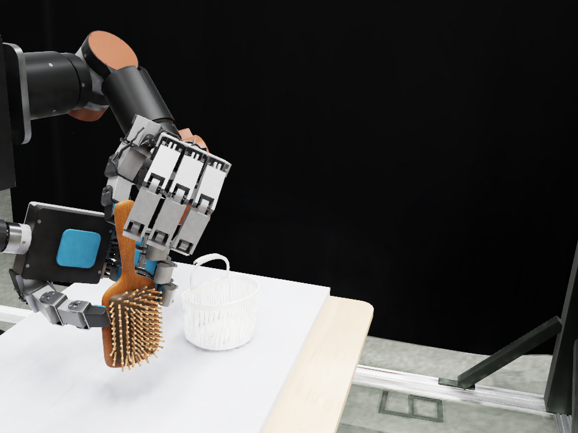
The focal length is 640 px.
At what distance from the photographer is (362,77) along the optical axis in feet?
6.820

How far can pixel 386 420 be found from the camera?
1.894 m

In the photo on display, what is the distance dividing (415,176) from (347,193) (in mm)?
244

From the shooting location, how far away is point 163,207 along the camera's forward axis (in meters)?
0.795

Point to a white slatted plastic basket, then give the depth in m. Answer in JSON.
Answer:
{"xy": [236, 337], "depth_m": 1.101}

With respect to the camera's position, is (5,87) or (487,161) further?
(487,161)

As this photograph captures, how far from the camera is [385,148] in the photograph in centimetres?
212.4

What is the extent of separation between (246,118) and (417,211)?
0.665 meters

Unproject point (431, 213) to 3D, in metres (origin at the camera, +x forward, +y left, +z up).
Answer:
(2.153, -0.484, 0.011)

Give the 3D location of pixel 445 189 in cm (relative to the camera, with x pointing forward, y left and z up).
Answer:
(211.1, -51.9, 8.9)

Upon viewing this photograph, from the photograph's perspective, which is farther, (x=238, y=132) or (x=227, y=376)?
(x=238, y=132)

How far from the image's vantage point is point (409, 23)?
6.487ft

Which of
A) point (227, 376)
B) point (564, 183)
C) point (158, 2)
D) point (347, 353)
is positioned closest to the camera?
point (227, 376)

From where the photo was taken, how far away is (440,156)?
82.07 inches

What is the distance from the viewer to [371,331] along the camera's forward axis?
92.40 inches

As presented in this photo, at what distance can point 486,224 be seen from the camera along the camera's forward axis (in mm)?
2121

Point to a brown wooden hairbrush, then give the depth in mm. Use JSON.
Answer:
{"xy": [123, 341], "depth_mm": 896}

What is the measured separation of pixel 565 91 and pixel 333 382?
4.369ft

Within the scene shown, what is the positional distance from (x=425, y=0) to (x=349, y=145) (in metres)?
0.520
